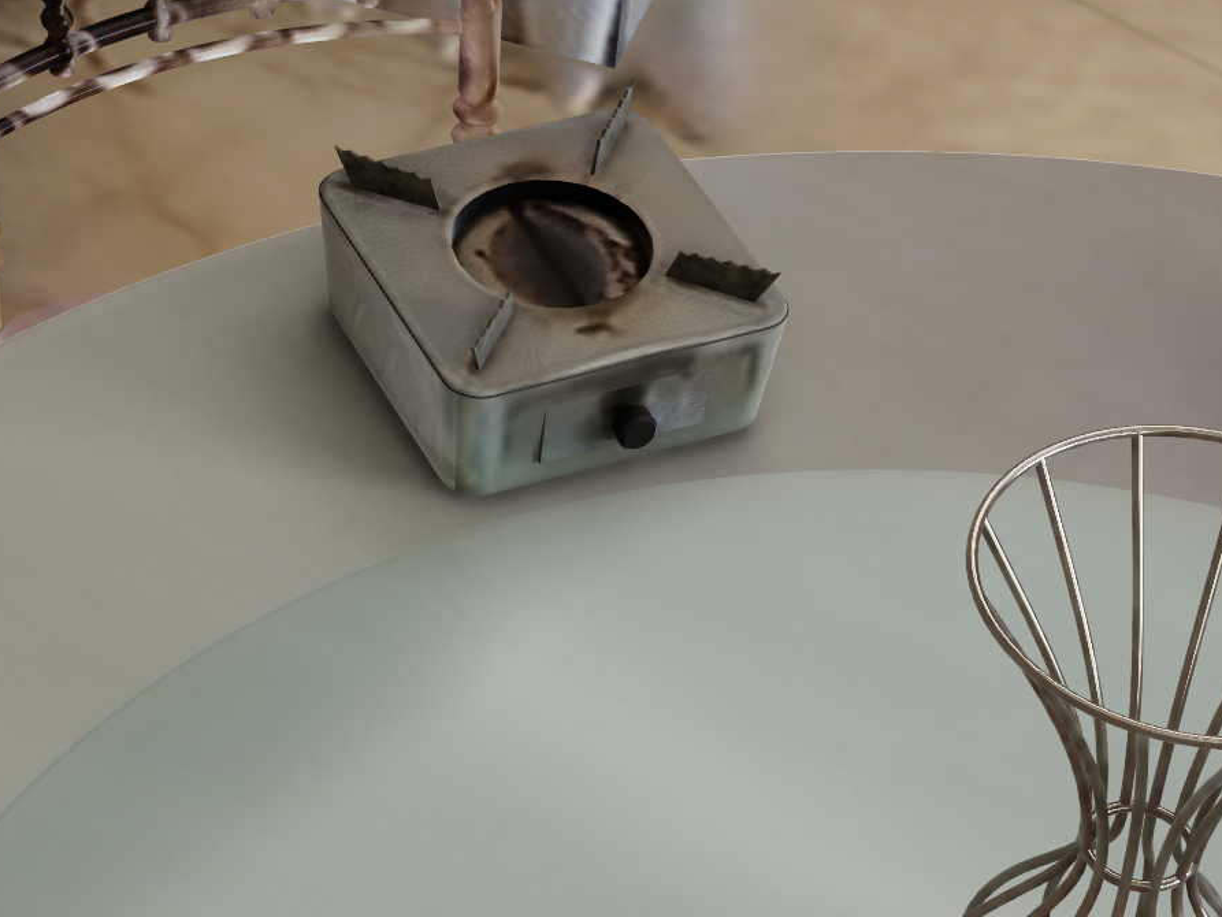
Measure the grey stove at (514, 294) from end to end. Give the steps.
Actual size: about 19.1 cm
Endpoints: (347, 335), (741, 240)
Size in pixels = sqrt((741 - 347)^2 + (335 - 240)^2) = 405 px
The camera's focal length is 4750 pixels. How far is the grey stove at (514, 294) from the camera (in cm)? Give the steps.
Distance from the camera = focal length * actual size / size in pixels = 4750 * 19.1 / 405 = 224.0 cm
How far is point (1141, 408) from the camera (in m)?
2.28
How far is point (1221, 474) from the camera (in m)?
2.25
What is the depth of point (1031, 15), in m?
3.81
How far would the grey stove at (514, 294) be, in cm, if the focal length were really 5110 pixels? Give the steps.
Distance from the camera = focal length * actual size / size in pixels = 5110 * 19.1 / 405 = 241.0 cm
